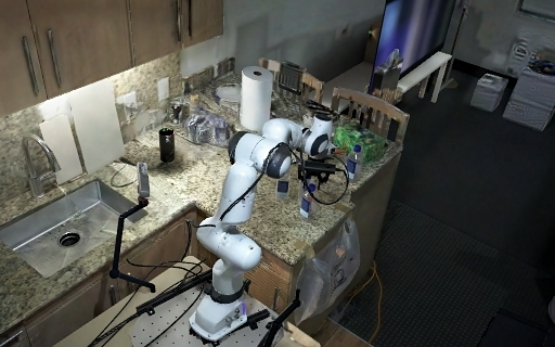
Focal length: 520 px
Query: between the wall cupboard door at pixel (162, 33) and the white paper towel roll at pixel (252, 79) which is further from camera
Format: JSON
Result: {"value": "white paper towel roll"}
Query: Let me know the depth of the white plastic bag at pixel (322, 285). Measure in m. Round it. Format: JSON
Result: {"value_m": 2.3}
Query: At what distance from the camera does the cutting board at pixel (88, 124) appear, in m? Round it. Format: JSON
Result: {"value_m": 2.4}
